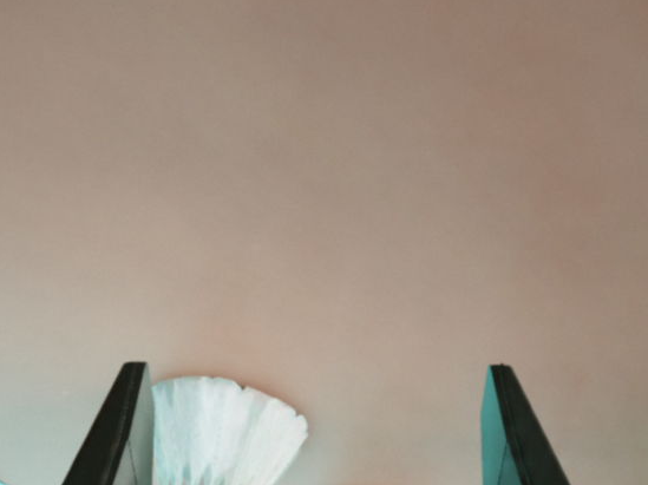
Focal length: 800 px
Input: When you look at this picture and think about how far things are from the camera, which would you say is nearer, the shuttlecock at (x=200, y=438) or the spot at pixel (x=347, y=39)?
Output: spot at pixel (x=347, y=39)
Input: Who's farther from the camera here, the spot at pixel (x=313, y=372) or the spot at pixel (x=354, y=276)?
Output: spot at pixel (x=313, y=372)
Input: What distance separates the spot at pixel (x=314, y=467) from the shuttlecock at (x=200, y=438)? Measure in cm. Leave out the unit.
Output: 7.1
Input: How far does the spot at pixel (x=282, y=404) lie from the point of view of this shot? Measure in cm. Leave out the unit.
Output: 28.6
